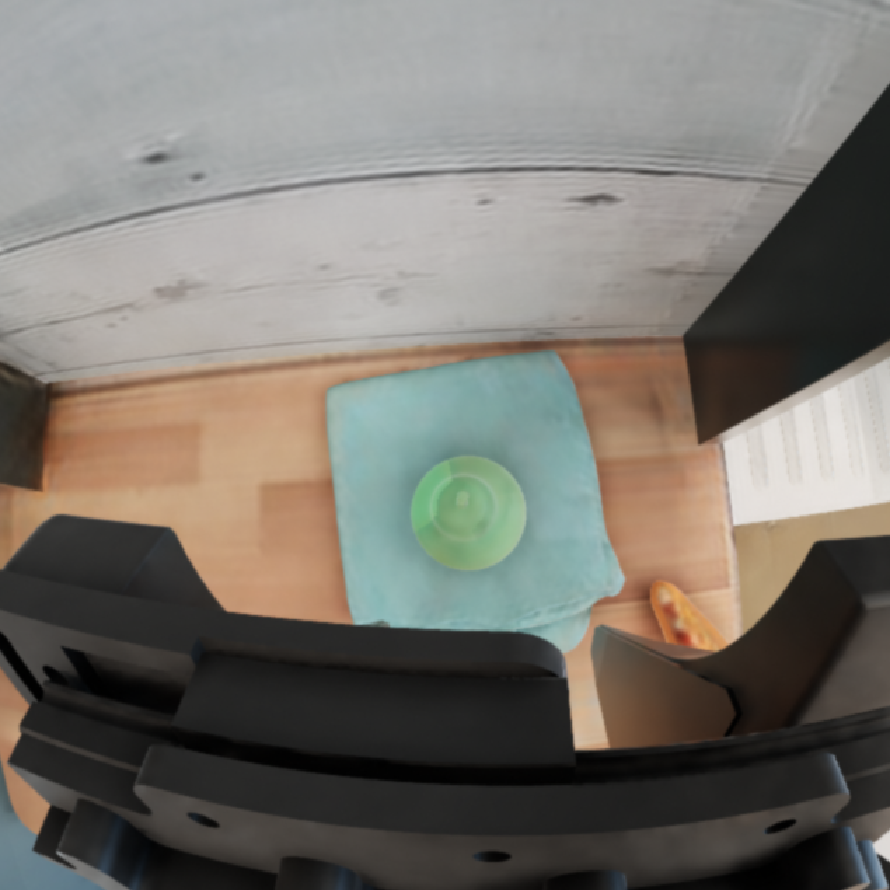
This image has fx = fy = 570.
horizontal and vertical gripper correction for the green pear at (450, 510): 12 millimetres left, 25 millimetres up
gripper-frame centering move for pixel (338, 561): 64 millimetres left, 25 millimetres down
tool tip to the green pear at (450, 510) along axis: 29 millimetres
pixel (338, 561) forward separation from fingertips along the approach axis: 60 millimetres
